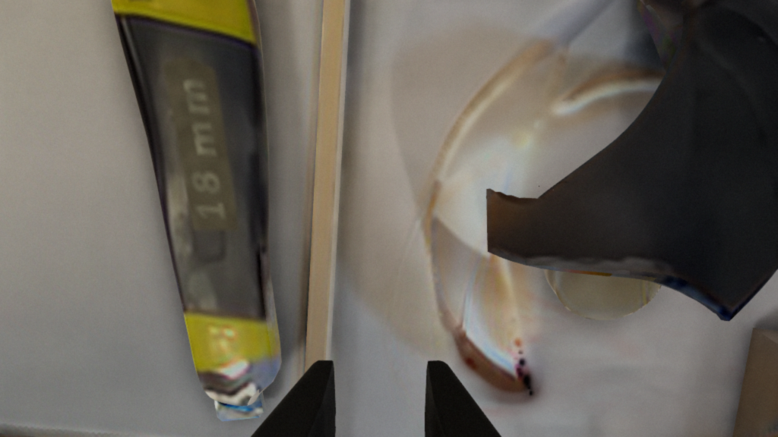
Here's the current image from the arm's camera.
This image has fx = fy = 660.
The left/right gap between the gripper fingers and the spot at pixel x=185, y=175 measures 2 in to the left.
The left/right gap between the gripper fingers and the spot at pixel x=71, y=384 measures 4 in to the left.
The left/right gap between the gripper fingers and the spot at pixel x=197, y=218 measures 2 in to the left.
The axial distance from the jaws to the spot at pixel x=71, y=384 is 3 in.
